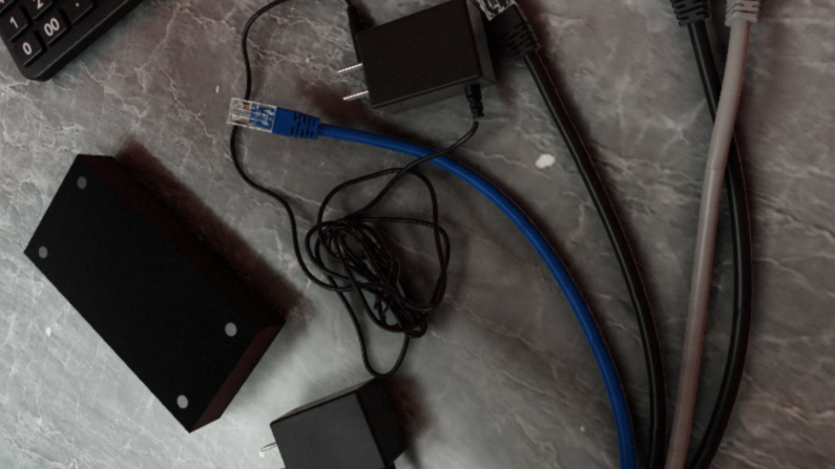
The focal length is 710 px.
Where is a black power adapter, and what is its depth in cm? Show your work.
Position in the image: (449, 54)
Opposite edges: (365, 81), (489, 53)
Span in the image = sqrt((489 - 365)^2 + (81 - 53)^2) = 127 px
Real span ≈ 5.4 cm
Distance from the camera = focal length * real span / span in the image = 710 * 5.4 / 127 = 30.2 cm
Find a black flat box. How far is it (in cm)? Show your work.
Position in the image: (155, 261)
Opposite edges: (51, 200), (244, 382)
Span in the image = sqrt((244 - 51)^2 + (382 - 200)^2) = 265 px
Real span ≈ 14.4 cm
Distance from the camera = focal length * real span / span in the image = 710 * 14.4 / 265 = 38.6 cm
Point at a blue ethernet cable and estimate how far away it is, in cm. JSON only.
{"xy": [607, 374], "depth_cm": 28.2}
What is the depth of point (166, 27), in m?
0.381
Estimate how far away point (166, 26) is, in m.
0.381
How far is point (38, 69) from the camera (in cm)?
40.3
